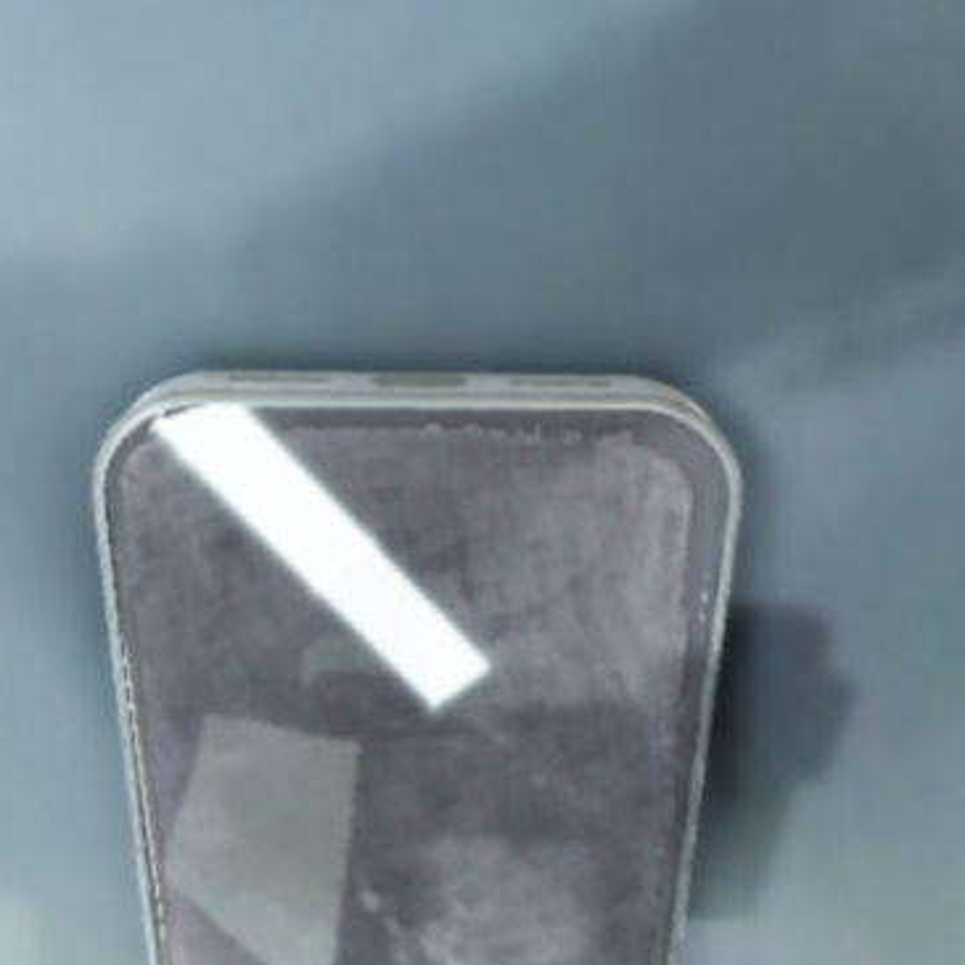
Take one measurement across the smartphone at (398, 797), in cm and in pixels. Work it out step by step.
Physical size ≈ 8.1 cm
Opposite edges: (130, 797), (700, 797)
Apparent size = 700 - 130 = 570 px
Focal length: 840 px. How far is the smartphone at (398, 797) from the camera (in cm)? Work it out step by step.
Distance = focal length · physical size / apparent size = 840 · 8.1 / 570 = 11.9 cm
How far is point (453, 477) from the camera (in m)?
0.10
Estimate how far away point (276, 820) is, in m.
0.12
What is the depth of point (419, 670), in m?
0.11
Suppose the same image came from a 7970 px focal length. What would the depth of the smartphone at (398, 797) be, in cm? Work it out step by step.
Distance = focal length · physical size / apparent size = 7970 · 8.1 / 570 = 113.3 cm
